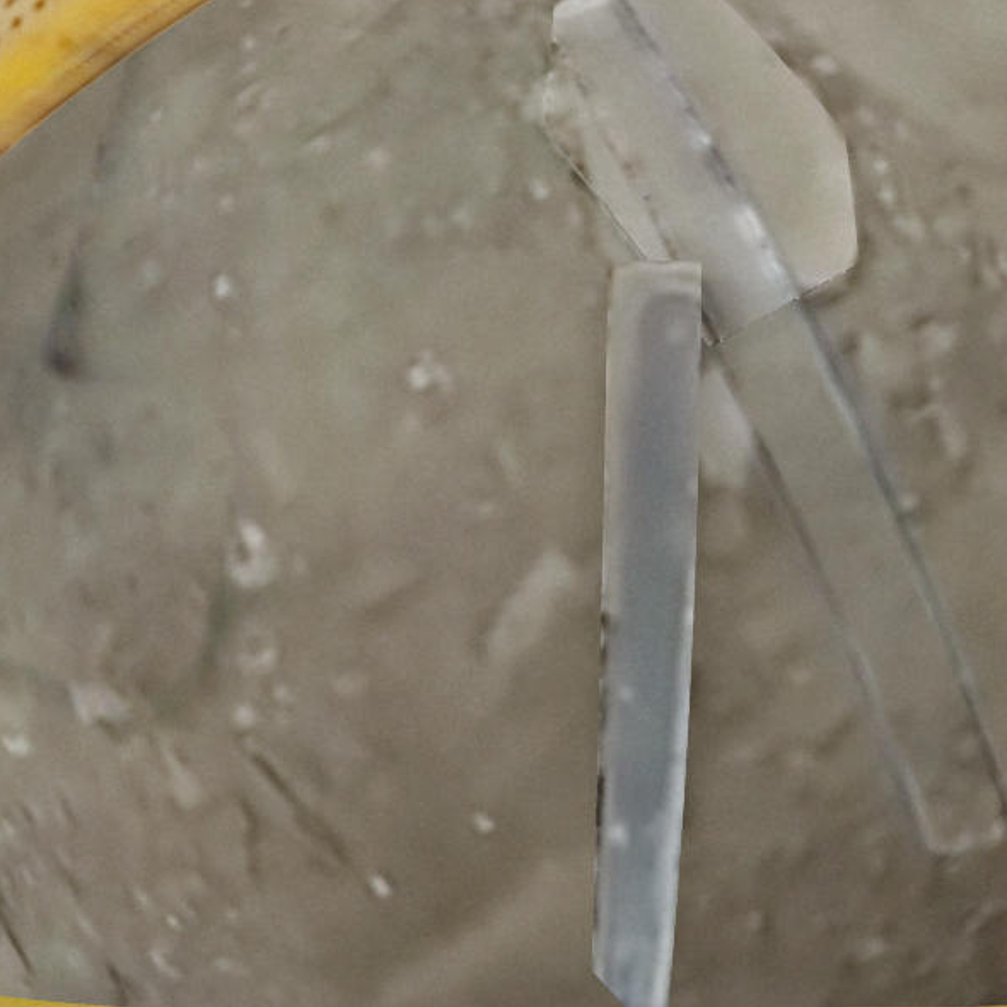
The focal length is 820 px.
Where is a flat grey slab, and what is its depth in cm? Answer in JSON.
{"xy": [637, 116], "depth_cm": 9.8}
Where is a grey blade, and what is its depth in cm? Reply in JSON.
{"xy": [651, 533], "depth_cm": 10.1}
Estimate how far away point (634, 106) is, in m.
0.10
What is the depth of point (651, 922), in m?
0.10
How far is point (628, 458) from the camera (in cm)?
10.0
